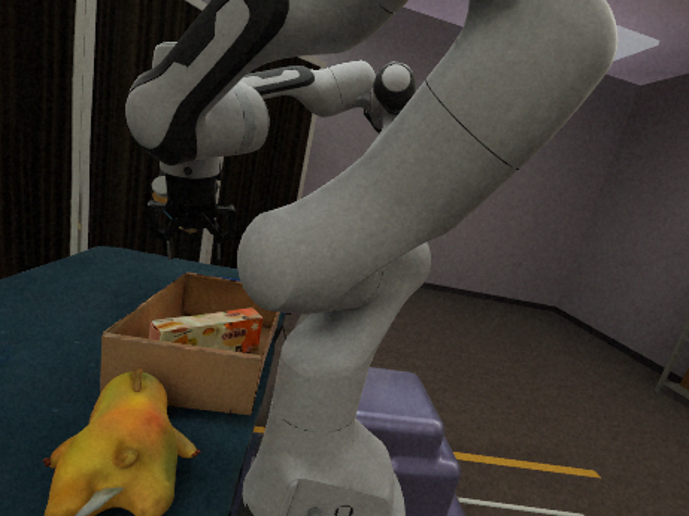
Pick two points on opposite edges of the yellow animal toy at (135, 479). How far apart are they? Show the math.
Actual span ≈ 13.5 cm
Edge pixels: (79, 432), (168, 507)
Apparent span = √((168 − 79)² + (507 − 432)²) = 116 px
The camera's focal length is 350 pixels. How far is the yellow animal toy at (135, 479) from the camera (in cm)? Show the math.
Depth = focal length × actual span ÷ apparent span = 350 × 13.5 ÷ 116 = 40.7 cm
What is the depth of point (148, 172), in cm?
154.6
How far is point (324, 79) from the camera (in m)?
0.87
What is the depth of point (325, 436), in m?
0.41
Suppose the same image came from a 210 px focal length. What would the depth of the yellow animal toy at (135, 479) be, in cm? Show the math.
Depth = focal length × actual span ÷ apparent span = 210 × 13.5 ÷ 116 = 24.4 cm
